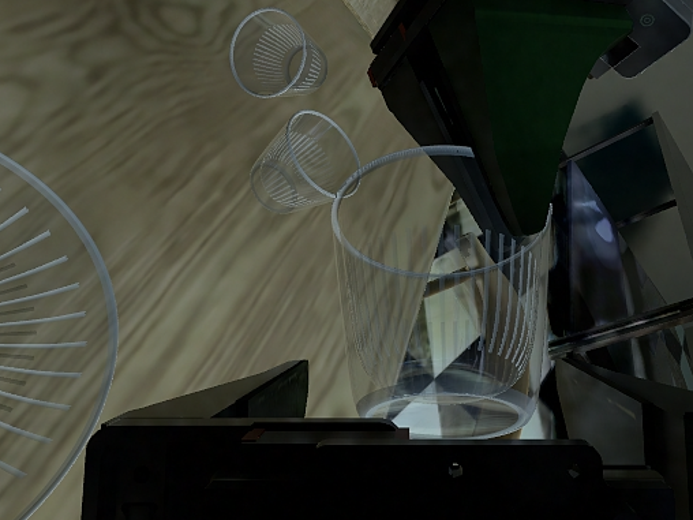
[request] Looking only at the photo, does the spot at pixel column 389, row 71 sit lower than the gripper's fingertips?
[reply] No
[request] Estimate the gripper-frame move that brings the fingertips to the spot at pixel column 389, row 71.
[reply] 17 mm to the left, 120 mm up, 5 mm forward
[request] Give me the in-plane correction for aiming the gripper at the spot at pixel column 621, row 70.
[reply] 100 mm to the right, 146 mm up
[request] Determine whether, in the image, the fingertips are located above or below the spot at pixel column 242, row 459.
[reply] Above
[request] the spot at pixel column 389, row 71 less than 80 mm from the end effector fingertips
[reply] No
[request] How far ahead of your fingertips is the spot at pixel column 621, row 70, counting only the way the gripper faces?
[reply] Roughly 72 mm
